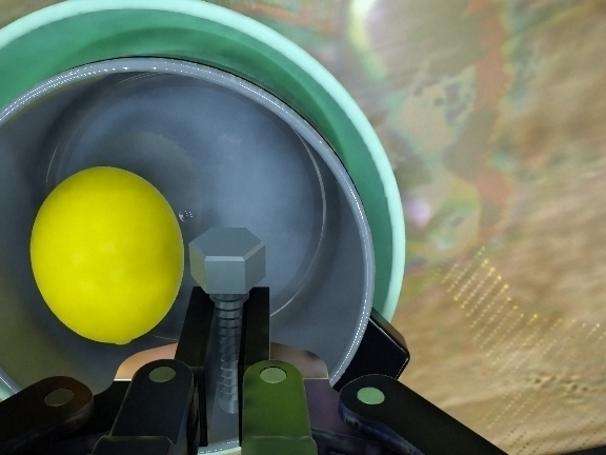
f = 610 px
Which is farther out, the yellow lemon seen at (104, 218) or the spot at (228, 256)? Answer: I think the yellow lemon seen at (104, 218).
the depth at the spot at (293, 277) (meters)? Answer: Around 0.24 meters.
Quick one: depth of the spot at (254, 419) (meters)? Answer: The camera is 0.11 meters from the spot at (254, 419).
camera to the spot at (226, 439) distance pls
Report lengths in meters. Answer: I'd estimate 0.19 meters.
what is distance of the spot at (170, 13) to the camera
Report lengths in meters. Answer: 0.16 meters.
What is the true 3D distance from the spot at (293, 277) to the yellow lemon seen at (104, 218) (meters)? Answer: I get 0.08 meters.
how far the spot at (226, 439) from the spot at (254, 419)
Report lengths in meters. Answer: Somewhere around 0.10 meters.
What's the z-distance of the spot at (184, 70) from the camera (meters)? Answer: Maybe 0.15 meters.
